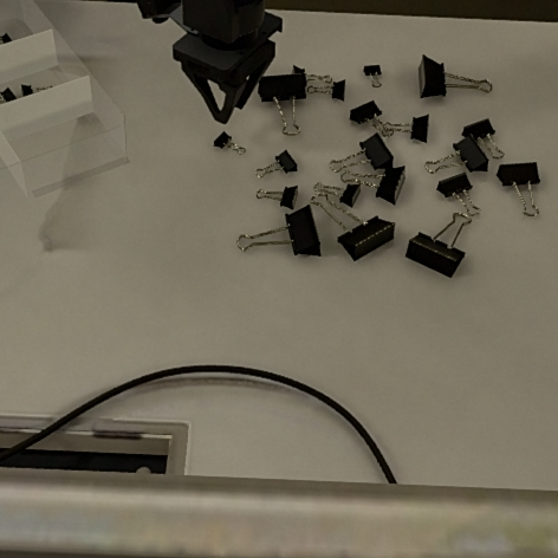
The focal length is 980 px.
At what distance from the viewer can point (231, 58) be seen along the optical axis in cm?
92.4

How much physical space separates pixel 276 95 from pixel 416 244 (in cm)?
26.6

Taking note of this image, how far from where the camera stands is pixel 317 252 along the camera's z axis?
95.3 cm

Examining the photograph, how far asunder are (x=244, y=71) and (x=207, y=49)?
1.60 inches

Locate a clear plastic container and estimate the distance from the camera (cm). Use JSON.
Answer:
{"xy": [80, 132], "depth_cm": 105.1}

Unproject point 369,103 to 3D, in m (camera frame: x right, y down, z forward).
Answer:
(0.100, -0.194, 1.086)

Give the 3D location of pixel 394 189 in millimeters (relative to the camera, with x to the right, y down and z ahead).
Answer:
(116, -90, 991)

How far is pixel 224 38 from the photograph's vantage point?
2.963ft

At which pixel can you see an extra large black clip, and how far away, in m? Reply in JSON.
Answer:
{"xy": [297, 91], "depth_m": 1.094}

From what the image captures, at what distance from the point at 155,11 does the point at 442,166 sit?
1.099 feet

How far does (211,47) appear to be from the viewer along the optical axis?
933 millimetres

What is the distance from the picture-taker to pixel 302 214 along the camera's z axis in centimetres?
96.4

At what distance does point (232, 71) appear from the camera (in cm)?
93.2

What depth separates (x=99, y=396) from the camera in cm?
82.0

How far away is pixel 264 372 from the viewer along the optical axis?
0.84 meters

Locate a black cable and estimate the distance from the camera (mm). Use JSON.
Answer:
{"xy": [307, 389], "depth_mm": 833}
